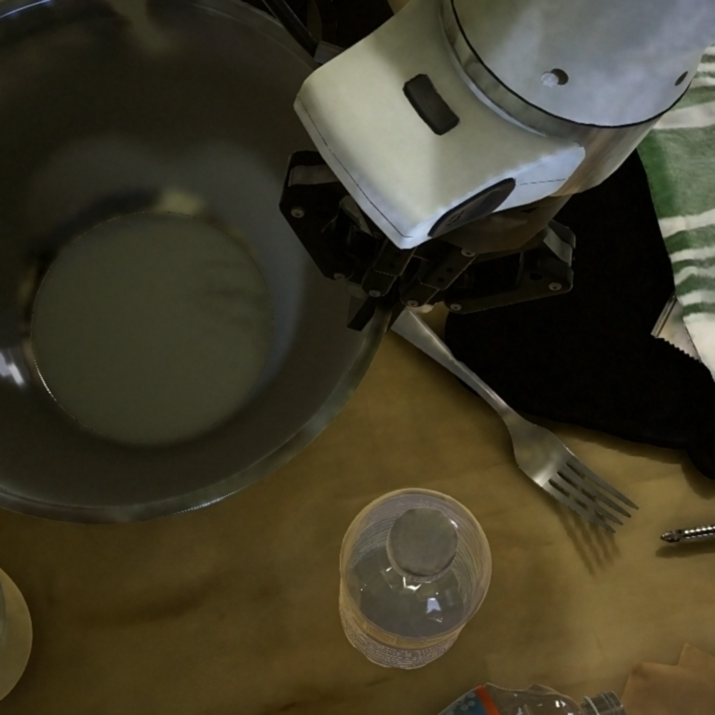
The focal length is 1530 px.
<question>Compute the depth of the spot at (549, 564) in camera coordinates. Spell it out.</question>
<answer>eighty centimetres</answer>
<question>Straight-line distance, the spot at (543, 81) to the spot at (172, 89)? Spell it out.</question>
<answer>thirty-five centimetres</answer>
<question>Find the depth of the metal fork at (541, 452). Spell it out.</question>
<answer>eighty-one centimetres</answer>
